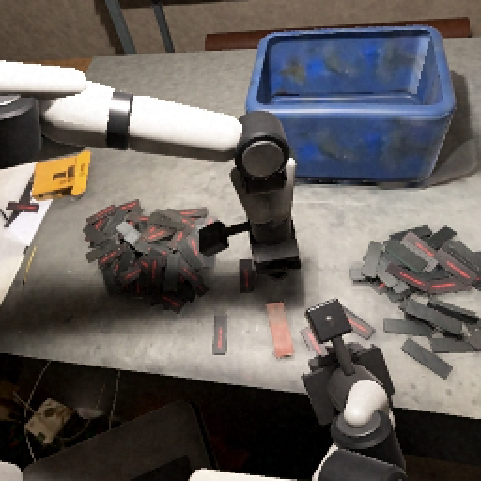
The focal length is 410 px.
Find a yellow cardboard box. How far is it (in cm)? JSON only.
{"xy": [57, 173], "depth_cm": 88.8}
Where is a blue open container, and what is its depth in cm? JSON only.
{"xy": [401, 76], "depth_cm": 82.0}
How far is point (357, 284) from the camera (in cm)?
65.4
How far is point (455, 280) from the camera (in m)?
0.623
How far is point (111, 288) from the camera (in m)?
0.722
